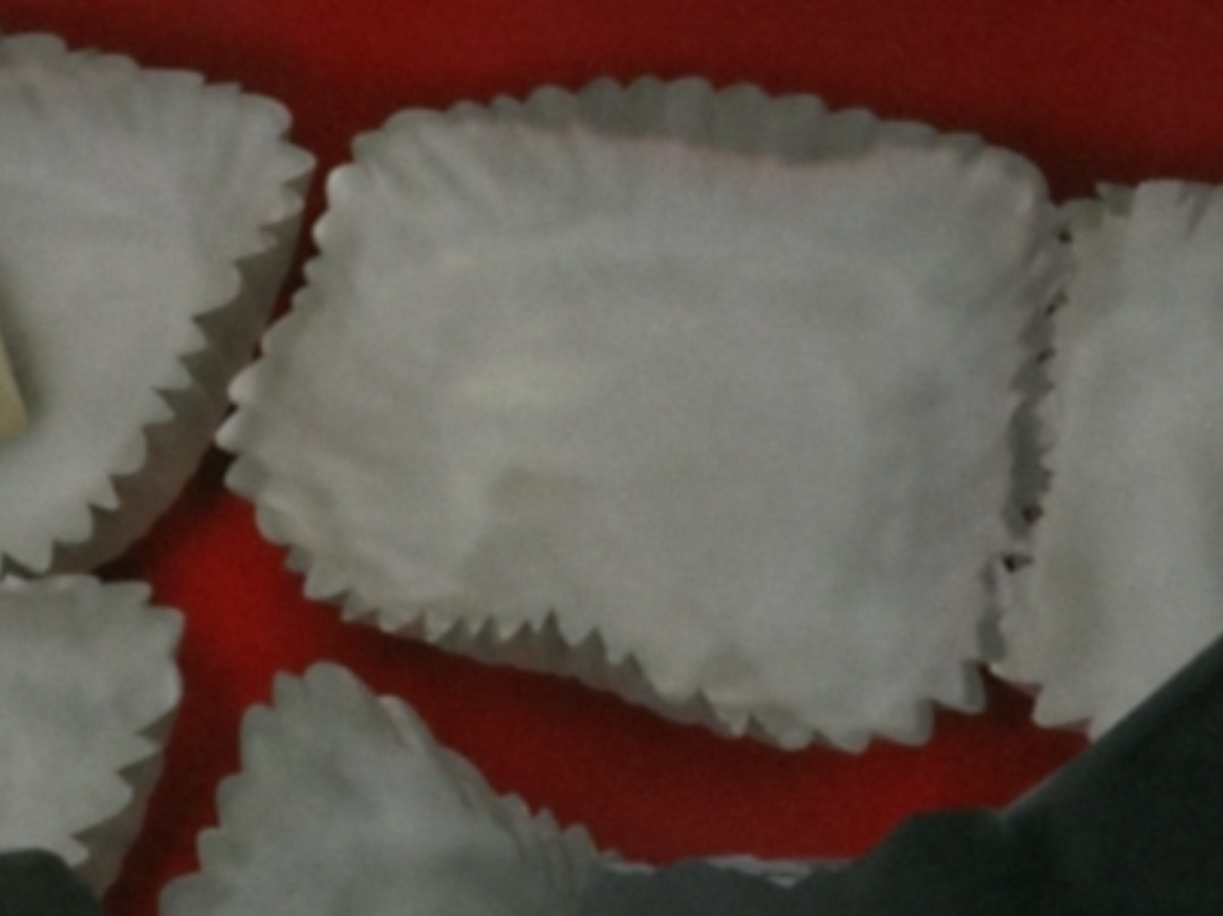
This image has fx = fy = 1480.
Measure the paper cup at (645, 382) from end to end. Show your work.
Physical size ~ 8.1 cm
Edge pixels: (298, 292), (1049, 487)
Size in the image = sqrt((1049 - 298)**2 + (487 - 292)**2) = 776 px
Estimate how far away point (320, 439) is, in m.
0.17
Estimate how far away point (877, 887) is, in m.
0.04
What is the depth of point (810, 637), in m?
0.17
